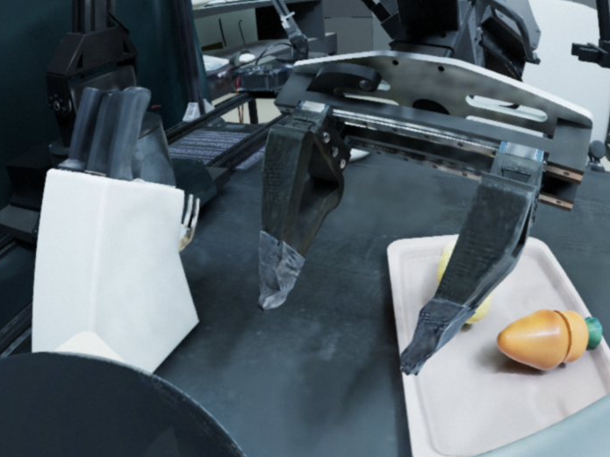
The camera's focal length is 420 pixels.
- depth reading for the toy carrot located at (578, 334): 21 cm
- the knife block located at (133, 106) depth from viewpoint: 21 cm
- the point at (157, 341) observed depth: 25 cm
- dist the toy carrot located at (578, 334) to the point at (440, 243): 15 cm
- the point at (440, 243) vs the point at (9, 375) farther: The point at (440, 243)
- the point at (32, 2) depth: 43 cm
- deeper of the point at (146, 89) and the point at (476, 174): The point at (146, 89)
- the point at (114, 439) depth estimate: 6 cm
